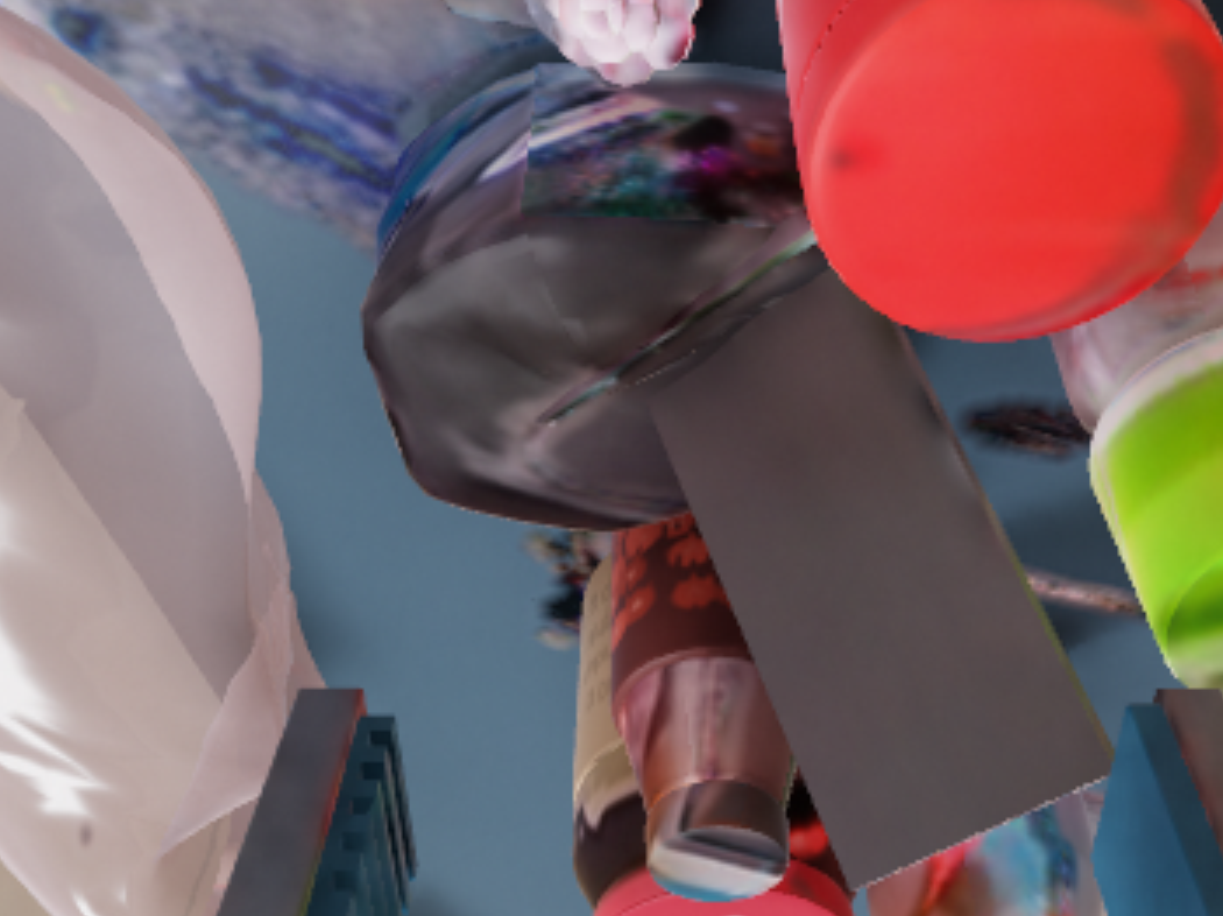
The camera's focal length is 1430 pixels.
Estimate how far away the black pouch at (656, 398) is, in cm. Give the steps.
Actual span ≈ 13.9 cm
Edges: (502, 80), (889, 876)
Span in the image = sqrt((889 - 502)^2 + (876 - 80)^2) = 885 px
Distance = focal length * actual span / span in the image = 1430 * 13.9 / 885 = 22.5 cm
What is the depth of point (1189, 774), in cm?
12.3
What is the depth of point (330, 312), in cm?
27.7
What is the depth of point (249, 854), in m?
0.115
